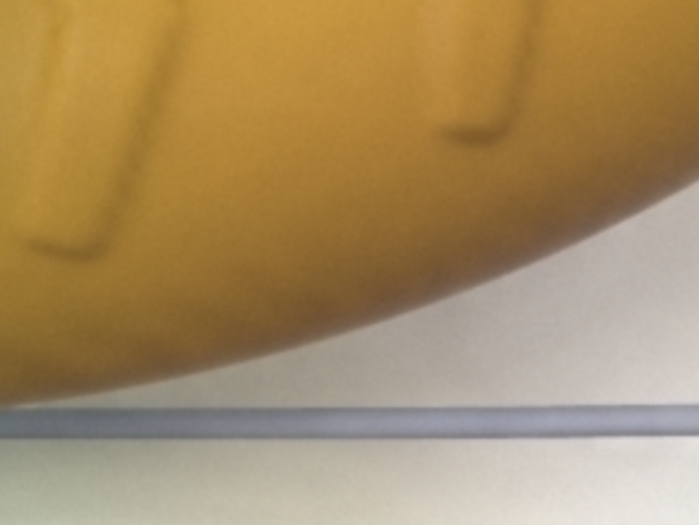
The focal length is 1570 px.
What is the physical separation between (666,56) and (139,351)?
43 millimetres

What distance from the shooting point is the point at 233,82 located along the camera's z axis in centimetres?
10.5

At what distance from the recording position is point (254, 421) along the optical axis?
162mm

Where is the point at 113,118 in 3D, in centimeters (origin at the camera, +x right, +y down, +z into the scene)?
(-1.5, -0.9, 10.3)

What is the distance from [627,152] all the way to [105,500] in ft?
0.247

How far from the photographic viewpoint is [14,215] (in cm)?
10.5

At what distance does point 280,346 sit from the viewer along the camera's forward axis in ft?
0.389

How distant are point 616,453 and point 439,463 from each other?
0.72 inches

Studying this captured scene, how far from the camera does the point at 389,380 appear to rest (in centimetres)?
16.6

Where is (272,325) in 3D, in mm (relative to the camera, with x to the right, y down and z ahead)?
(-6, 5, 114)

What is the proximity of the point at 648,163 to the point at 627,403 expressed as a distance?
2.03 inches

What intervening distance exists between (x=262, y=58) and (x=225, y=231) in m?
0.012

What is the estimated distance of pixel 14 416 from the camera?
0.544 feet

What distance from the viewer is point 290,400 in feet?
0.545

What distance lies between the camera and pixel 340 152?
0.106m

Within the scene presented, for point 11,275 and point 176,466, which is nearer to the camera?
point 11,275

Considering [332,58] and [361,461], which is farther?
[361,461]

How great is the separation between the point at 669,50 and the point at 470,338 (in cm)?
6.2

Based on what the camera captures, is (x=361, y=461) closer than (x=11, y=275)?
No

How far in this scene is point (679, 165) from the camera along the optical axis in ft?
0.386

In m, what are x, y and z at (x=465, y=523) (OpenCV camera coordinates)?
(0.012, 0.026, 0.158)
